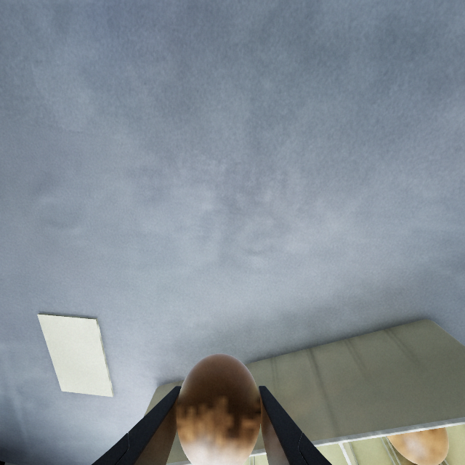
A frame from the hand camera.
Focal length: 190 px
end effector tip to the cream rectangular panel near (78, 357) distance	20 cm
